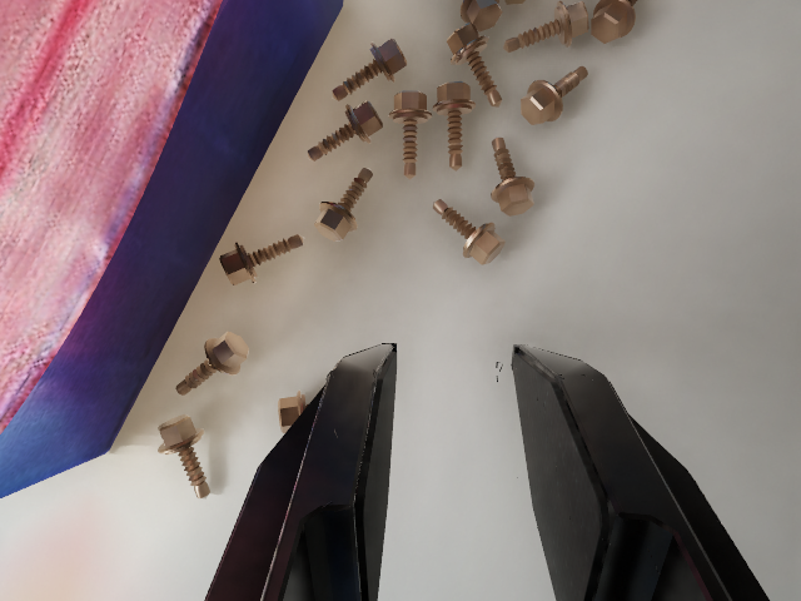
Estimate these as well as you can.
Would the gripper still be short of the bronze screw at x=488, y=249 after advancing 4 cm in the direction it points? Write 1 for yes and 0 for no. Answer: 0
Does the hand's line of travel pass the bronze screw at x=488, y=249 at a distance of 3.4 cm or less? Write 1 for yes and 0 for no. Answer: 1
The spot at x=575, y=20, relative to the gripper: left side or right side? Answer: right
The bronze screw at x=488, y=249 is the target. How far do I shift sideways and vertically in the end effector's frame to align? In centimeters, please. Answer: right by 0.9 cm, up by 1.5 cm
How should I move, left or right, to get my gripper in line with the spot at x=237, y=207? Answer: left
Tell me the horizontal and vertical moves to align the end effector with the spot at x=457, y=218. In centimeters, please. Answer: right by 0.1 cm, up by 2.0 cm
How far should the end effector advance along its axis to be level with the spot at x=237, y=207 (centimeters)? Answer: roughly 3.6 cm
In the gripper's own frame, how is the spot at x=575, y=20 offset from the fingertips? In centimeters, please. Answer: right by 3.0 cm, up by 6.4 cm, forward by 5.4 cm
